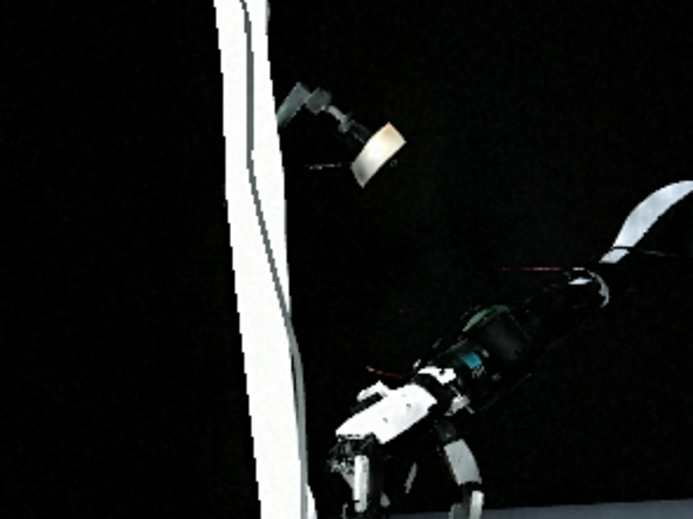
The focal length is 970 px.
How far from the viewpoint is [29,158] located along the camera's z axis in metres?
0.938

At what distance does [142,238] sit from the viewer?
0.979 m

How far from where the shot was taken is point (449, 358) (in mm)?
1012

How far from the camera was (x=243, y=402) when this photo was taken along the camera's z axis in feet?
3.277

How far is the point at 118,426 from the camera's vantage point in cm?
96.0

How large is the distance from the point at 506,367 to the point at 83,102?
20.00 inches

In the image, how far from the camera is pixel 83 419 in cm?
92.7

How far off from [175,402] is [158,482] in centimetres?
18.8

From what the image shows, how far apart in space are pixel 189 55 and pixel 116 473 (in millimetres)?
336

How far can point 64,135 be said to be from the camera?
37.29 inches

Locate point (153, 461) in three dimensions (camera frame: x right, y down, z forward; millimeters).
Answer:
(-178, 187, 880)

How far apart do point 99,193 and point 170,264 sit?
0.100 m

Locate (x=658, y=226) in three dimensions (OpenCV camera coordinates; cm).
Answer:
(34.8, -3.5, 113.6)

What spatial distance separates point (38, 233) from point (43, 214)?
1.9cm

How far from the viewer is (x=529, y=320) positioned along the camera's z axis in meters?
1.063

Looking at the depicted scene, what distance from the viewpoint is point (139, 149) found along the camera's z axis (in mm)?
973

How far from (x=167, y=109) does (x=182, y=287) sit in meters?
0.181

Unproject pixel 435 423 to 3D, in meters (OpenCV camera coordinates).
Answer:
(0.087, 0.162, 0.962)
